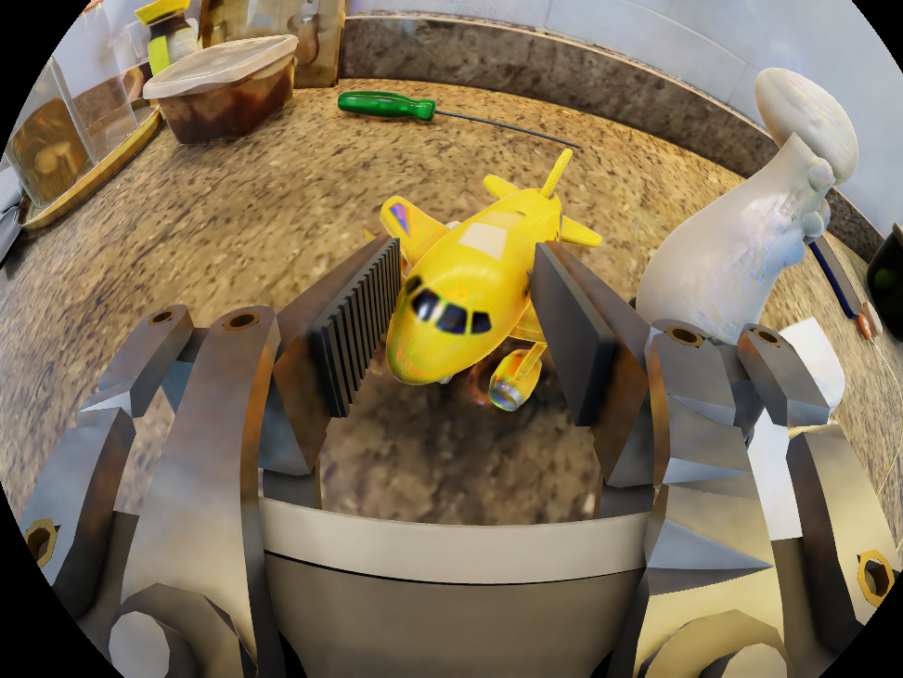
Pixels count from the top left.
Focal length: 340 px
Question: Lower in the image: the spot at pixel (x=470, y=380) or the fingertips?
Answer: the spot at pixel (x=470, y=380)

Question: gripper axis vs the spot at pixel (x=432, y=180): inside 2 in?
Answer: yes

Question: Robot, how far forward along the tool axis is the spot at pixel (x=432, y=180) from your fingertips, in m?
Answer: 0.118 m

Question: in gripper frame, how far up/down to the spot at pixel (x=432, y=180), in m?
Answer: up by 0.022 m

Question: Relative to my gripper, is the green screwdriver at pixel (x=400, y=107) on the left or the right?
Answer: left

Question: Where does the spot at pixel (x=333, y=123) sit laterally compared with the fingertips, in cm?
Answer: left by 11.6 cm

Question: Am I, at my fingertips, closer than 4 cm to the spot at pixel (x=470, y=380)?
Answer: no

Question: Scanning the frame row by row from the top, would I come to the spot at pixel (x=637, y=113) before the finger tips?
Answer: yes

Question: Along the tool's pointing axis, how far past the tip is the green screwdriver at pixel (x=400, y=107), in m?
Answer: 0.179 m

